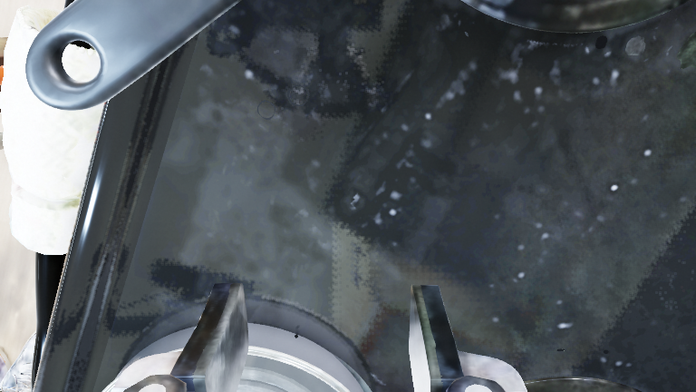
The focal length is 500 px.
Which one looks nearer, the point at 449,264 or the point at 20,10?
the point at 449,264

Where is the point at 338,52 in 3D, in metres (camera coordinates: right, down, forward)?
(-0.005, -0.079, 0.273)

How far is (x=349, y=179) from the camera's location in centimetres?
29.8

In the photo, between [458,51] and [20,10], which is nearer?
[458,51]

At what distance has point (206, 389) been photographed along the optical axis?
0.316 ft

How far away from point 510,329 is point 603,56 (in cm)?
18.2

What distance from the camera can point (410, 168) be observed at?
11.66 inches

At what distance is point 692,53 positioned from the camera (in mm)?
276

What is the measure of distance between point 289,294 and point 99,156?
0.463 feet

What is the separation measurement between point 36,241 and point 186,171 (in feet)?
0.535

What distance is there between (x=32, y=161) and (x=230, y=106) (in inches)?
6.55

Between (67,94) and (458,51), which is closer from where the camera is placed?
(67,94)

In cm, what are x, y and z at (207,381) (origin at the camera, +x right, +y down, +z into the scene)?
(-2.8, 3.6, 9.8)

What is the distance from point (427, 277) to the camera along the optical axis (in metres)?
0.322

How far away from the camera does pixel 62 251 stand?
381 millimetres

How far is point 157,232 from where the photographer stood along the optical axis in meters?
0.308

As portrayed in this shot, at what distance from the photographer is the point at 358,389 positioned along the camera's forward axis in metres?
0.340
